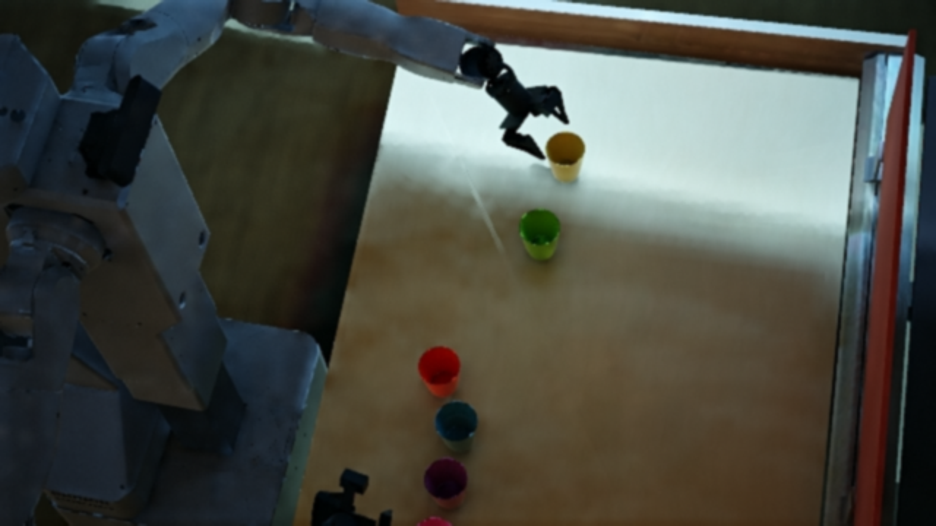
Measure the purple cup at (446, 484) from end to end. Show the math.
Real size: about 8.7 cm
Edge pixels: (446, 458), (446, 508)
Apparent size = 508 - 458 = 50 px
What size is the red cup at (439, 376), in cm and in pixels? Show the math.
Real size: about 9.4 cm
Edge pixels: (439, 346), (439, 397)
Apparent size = 397 - 346 = 51 px
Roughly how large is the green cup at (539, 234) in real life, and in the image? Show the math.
Real size: about 9.7 cm
Edge pixels: (539, 209), (539, 259)
Apparent size = 259 - 209 = 50 px
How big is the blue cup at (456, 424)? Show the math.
Real size: about 8.9 cm
Edge pixels: (456, 402), (456, 451)
Apparent size = 451 - 402 = 49 px
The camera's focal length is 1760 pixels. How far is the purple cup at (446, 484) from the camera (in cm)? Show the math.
Distance from the camera = focal length * real size / apparent size = 1760 * 8.7 / 50 = 306.2 cm
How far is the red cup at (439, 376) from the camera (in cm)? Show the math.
Distance from the camera = focal length * real size / apparent size = 1760 * 9.4 / 51 = 324.4 cm
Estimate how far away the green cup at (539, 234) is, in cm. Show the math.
Distance from the camera = focal length * real size / apparent size = 1760 * 9.7 / 50 = 341.4 cm
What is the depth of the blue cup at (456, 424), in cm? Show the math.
Distance from the camera = focal length * real size / apparent size = 1760 * 8.9 / 49 = 319.7 cm
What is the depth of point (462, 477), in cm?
313.8
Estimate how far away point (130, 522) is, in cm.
372.9
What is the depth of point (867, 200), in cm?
332.5
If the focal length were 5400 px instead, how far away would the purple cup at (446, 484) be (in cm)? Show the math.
Distance from the camera = focal length * real size / apparent size = 5400 * 8.7 / 50 = 939.6 cm
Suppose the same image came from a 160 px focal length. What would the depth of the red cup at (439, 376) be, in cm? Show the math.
Distance from the camera = focal length * real size / apparent size = 160 * 9.4 / 51 = 29.5 cm
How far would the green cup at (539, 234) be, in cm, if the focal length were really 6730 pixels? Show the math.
Distance from the camera = focal length * real size / apparent size = 6730 * 9.7 / 50 = 1305.6 cm
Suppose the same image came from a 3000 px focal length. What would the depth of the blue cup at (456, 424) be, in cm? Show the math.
Distance from the camera = focal length * real size / apparent size = 3000 * 8.9 / 49 = 544.9 cm
